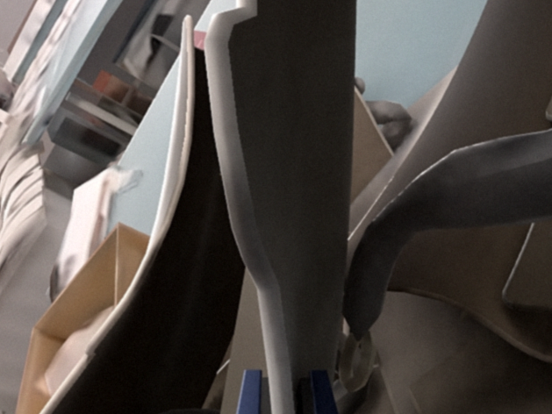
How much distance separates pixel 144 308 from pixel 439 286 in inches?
5.61

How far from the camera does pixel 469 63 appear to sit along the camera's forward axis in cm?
36.7

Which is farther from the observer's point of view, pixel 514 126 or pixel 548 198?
pixel 514 126

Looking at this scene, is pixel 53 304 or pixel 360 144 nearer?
pixel 360 144

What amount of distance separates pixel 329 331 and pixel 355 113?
1.020 ft

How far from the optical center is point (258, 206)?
91 millimetres

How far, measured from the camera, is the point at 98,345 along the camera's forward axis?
0.245m

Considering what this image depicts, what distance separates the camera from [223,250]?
1.228ft

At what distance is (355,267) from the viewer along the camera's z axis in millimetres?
154

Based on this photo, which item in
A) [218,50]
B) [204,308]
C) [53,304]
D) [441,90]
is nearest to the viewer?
[218,50]

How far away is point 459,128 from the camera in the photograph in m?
0.330

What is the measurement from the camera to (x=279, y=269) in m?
0.101

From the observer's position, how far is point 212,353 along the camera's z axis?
15.25 inches

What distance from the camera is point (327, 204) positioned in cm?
13.9

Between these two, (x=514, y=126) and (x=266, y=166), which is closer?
(x=266, y=166)

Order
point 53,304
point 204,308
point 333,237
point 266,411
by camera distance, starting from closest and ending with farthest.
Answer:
point 266,411 → point 333,237 → point 204,308 → point 53,304

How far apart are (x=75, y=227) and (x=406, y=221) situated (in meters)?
0.945

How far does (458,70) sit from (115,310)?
25.3 cm

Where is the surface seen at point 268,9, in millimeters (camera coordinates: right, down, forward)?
(-1, -34, 103)

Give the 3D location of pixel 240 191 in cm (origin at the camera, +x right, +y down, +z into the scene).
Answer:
(-0.5, -0.2, 8.5)

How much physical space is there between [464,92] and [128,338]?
0.231 metres

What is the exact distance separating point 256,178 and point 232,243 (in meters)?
0.291

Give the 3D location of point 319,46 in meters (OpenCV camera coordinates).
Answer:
(0.009, -0.034, 0.128)
